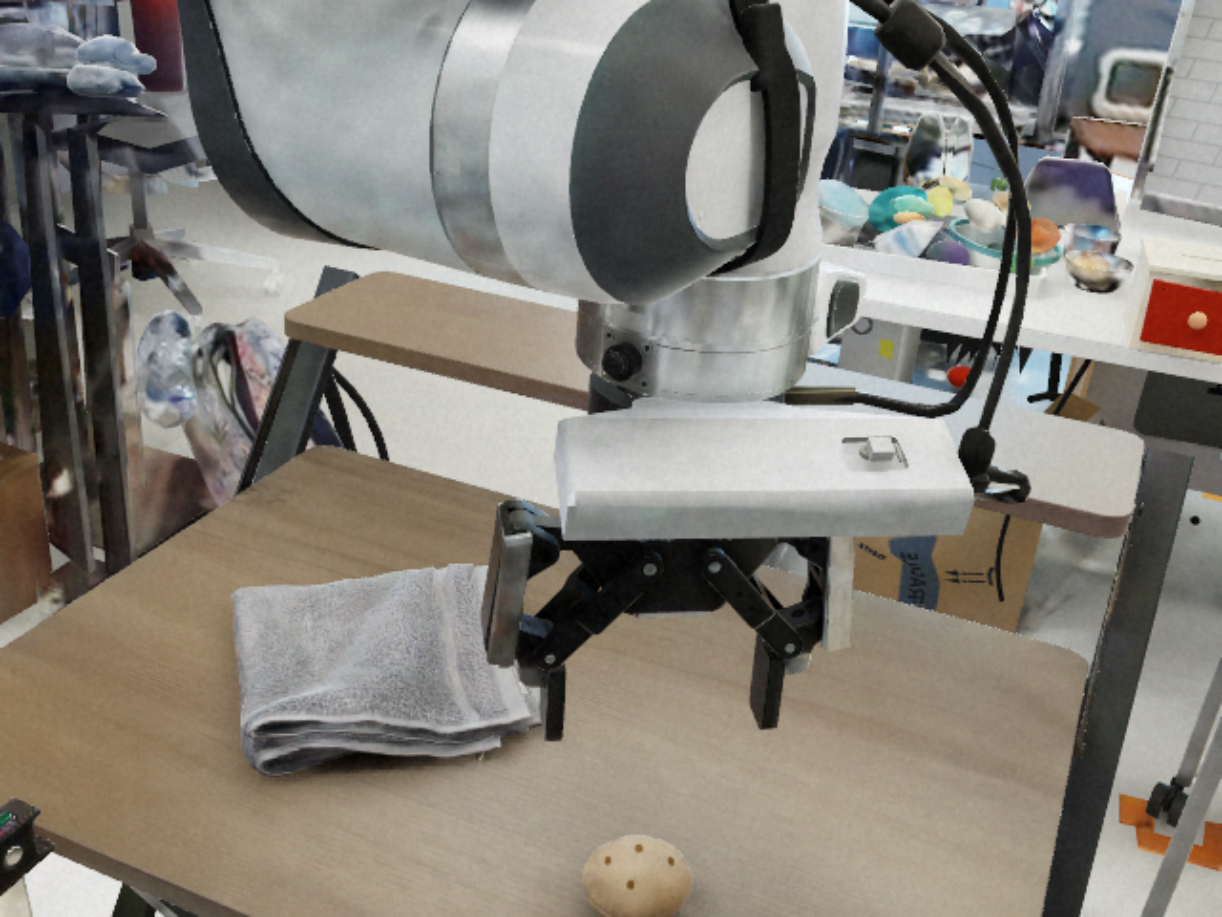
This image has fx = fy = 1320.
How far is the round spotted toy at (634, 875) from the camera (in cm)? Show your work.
Physical size ~ 5.5 cm
Endpoints: (582, 875), (693, 875)
Size in pixels = 693 - 582 = 111 px
Distance from the camera = focal length * physical size / size in pixels = 1320 * 5.5 / 111 = 65.4 cm
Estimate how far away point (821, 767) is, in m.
0.774
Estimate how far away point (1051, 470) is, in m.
0.856
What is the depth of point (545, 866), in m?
0.687
